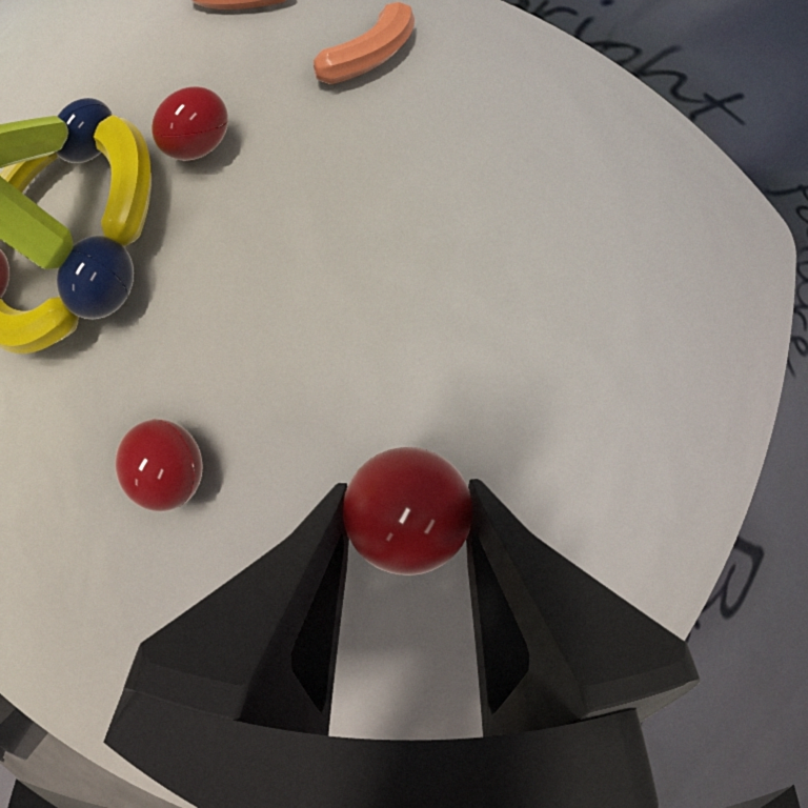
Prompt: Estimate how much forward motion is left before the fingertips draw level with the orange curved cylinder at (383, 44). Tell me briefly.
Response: Still 12.4 cm.

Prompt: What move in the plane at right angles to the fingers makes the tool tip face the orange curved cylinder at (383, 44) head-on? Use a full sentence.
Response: The offset is 1.2 cm to the left and 15.9 cm up.

